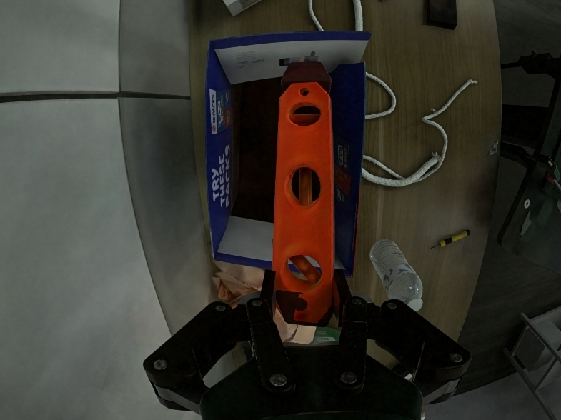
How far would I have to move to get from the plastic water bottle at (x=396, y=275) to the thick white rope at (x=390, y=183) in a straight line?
17.0 centimeters
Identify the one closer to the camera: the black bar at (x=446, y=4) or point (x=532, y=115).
the black bar at (x=446, y=4)
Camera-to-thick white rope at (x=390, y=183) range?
49.5 centimeters
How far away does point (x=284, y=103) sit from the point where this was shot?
21.1 centimeters
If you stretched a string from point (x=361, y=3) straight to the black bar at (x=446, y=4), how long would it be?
17.3 centimeters
